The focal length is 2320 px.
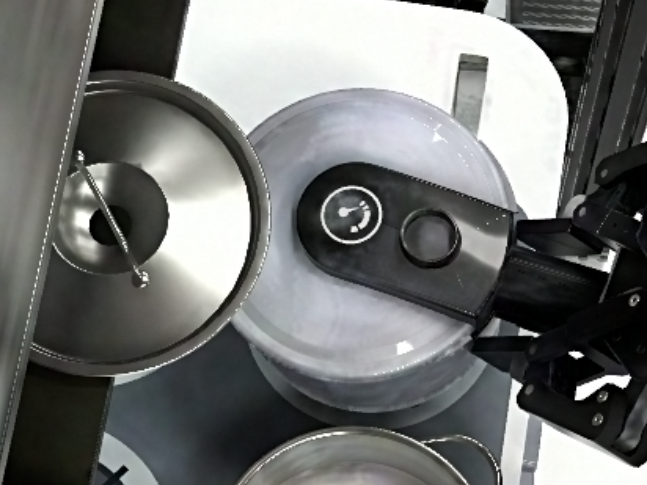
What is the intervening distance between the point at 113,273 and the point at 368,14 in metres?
0.311

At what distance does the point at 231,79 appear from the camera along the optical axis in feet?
3.607

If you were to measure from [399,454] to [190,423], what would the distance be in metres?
0.104

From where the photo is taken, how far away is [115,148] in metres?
0.857

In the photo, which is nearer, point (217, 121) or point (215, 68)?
point (217, 121)

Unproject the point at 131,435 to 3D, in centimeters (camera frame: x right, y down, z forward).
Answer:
(-8.7, 8.7, 104.3)

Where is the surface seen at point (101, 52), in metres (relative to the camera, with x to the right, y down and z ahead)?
(-0.084, -0.072, 0.877)

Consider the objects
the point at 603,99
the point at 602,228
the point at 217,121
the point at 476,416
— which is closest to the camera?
the point at 217,121

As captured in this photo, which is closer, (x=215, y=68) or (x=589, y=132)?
(x=215, y=68)

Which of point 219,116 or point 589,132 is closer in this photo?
point 219,116

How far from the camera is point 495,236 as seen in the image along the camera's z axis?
3.141ft

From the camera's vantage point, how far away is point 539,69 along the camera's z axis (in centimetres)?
109.7

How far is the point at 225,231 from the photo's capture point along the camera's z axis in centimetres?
84.9

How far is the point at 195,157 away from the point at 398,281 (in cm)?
13.0

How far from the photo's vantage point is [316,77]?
109.9 centimetres

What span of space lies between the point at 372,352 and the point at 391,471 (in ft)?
0.297

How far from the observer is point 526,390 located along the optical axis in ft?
3.049

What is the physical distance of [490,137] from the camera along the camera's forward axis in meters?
1.086

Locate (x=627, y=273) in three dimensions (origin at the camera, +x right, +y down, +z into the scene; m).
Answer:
(0.120, 0.012, 0.919)

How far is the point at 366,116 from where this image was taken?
0.989 meters

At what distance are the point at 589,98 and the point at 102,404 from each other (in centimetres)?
57.3

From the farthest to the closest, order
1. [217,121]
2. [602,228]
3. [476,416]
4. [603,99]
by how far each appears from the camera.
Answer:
[603,99] → [476,416] → [602,228] → [217,121]

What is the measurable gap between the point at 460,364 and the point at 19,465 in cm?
25.1
